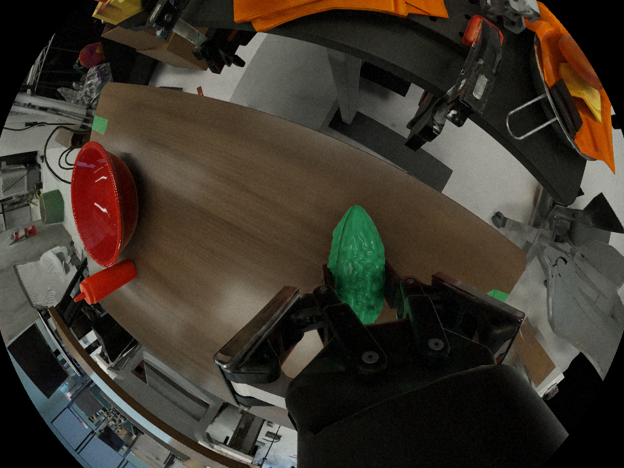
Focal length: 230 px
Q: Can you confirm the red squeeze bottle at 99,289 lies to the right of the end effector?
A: no
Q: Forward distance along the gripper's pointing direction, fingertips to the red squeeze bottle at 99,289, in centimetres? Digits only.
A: 1.0
